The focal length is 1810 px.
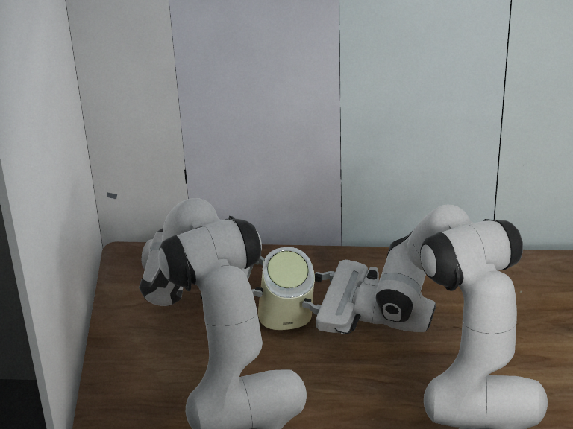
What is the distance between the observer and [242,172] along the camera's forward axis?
4.393 m

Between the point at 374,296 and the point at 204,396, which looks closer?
the point at 204,396

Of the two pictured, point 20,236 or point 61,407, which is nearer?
point 20,236

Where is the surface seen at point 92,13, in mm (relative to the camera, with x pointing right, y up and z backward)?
(-435, 451, -4052)

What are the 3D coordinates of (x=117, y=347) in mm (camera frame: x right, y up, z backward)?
(-399, -314, -4265)

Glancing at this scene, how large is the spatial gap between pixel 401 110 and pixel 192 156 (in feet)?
1.725

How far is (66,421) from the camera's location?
412.2cm

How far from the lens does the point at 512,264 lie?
3.721 metres

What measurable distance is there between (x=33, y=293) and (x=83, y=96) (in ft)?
2.248

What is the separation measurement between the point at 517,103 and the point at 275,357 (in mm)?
815

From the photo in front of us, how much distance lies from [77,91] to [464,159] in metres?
0.933

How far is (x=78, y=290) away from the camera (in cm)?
426.5

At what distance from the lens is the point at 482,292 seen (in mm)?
3635

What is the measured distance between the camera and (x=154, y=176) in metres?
4.420

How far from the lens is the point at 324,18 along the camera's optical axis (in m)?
4.029

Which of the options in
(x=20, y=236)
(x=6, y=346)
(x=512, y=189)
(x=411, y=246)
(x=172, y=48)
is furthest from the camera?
(x=6, y=346)

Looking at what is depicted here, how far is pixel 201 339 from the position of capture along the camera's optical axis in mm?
4275
